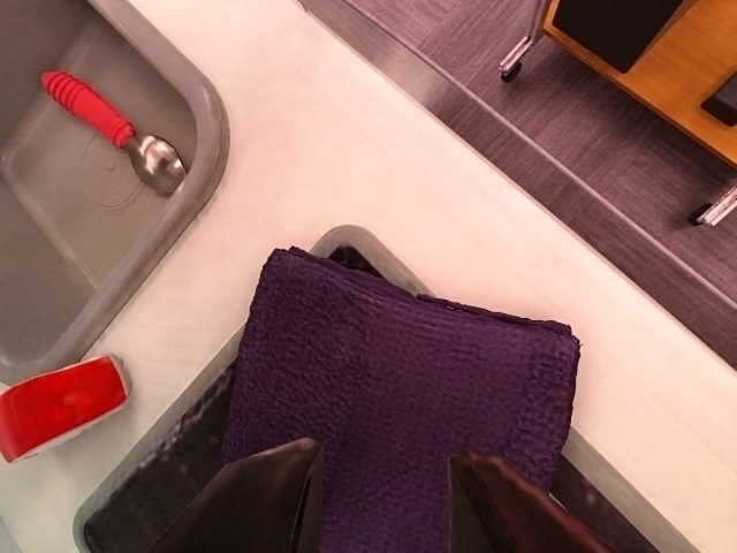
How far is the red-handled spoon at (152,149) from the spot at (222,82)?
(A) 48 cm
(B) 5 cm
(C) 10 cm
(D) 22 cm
C
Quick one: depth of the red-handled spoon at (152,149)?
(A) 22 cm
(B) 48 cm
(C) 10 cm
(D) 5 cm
A
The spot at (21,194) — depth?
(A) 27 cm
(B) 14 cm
A
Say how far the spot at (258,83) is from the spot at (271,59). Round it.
1 cm
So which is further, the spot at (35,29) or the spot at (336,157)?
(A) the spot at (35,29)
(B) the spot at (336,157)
A
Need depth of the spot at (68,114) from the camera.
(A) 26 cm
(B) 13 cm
A
